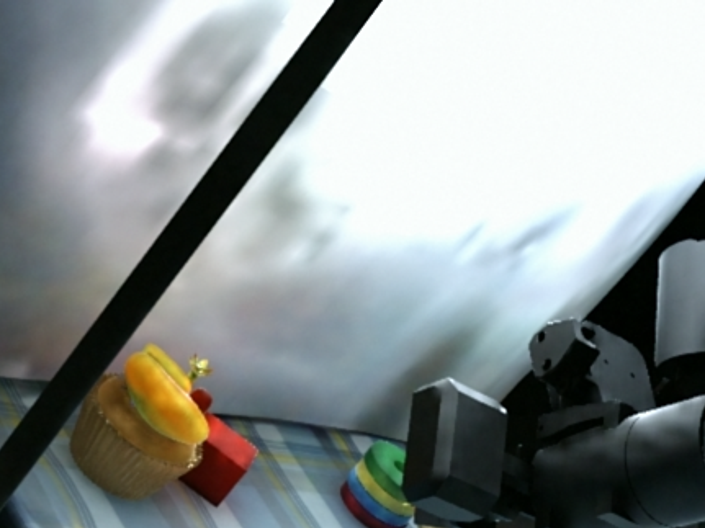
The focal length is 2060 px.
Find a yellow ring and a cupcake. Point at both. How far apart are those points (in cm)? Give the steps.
Yellow ring: at (408, 509), depth ≈ 117.7 cm
Cupcake: at (133, 419), depth ≈ 101.0 cm
Offset in the image plane ≈ 14.3 cm
Depth offset = 117.7 - 101.0 = 16.7 cm
Total distance = √(offset in the image plane² + depth offset²) = √(14.3² + 16.7²) = 22.0 cm
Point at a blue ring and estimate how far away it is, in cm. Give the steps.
Pixel: (381, 515)
Edges: (348, 477), (403, 524)
Size in pixels = √((403 - 348)² + (524 - 477)²) = 72 px
Real size ≈ 4.2 cm
Distance from the camera = focal length × real size / size in pixels = 2060 × 4.2 / 72 = 120.2 cm
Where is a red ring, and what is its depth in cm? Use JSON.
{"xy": [377, 523], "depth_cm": 117.6}
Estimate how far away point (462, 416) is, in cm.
98.3
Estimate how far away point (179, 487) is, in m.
1.075
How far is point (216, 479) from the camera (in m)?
1.076
